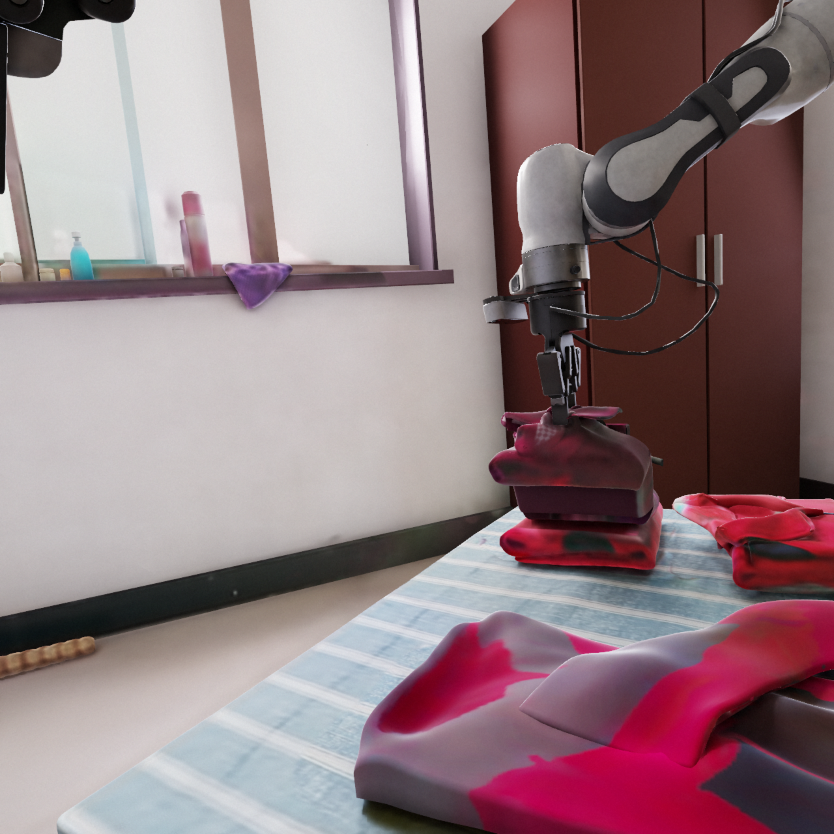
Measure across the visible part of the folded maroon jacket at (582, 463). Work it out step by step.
Real span ≈ 21.6 cm
Edges: (491, 459), (652, 467)
Span in pixels = sqrt((652 - 491)^2 + (467 - 459)^2) = 161 px
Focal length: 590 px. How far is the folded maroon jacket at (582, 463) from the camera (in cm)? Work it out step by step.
Depth = focal length * real span / span in pixels = 590 * 21.6 / 161 = 79.2 cm
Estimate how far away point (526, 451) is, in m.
0.821
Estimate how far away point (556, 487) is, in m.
0.878
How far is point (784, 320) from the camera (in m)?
2.093
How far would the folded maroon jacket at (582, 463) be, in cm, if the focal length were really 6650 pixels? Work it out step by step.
Depth = focal length * real span / span in pixels = 6650 * 21.6 / 161 = 892.2 cm
